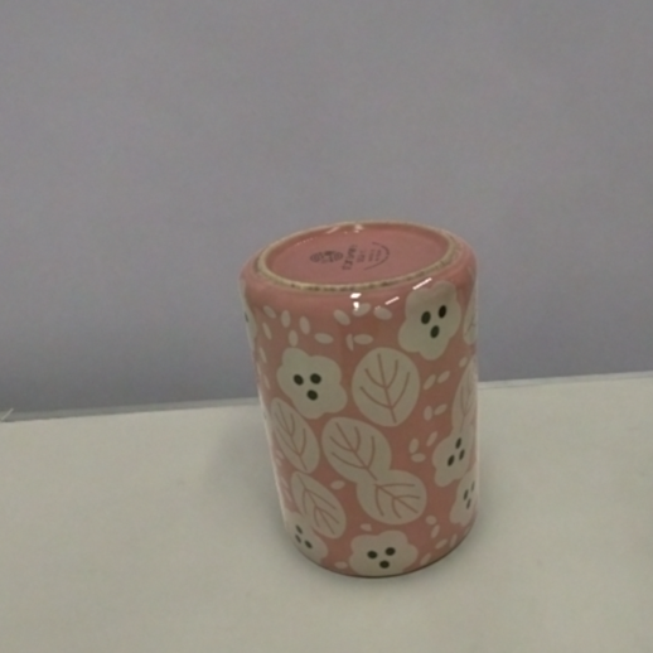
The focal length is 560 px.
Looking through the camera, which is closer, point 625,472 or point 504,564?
point 504,564

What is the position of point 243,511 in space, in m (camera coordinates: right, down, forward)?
(-0.037, 0.084, 0.260)

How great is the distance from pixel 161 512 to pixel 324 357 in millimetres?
141

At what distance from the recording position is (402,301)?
16.8 centimetres

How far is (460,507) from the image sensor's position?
21.4 centimetres

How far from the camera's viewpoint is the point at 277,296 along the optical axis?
0.18 m

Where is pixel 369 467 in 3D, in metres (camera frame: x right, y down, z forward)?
(0.015, 0.048, 0.191)

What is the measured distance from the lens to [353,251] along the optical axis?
0.21 metres

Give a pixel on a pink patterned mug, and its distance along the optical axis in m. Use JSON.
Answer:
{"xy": [367, 468], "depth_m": 0.191}

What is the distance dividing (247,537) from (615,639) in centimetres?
14.7

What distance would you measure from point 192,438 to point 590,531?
0.684ft

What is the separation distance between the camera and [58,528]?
26.8 cm

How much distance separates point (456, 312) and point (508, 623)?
11.1cm

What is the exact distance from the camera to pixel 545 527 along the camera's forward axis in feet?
0.74

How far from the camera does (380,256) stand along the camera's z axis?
0.20 metres

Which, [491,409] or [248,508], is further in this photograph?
[491,409]

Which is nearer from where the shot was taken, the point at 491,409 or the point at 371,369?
the point at 371,369

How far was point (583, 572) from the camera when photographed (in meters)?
0.20
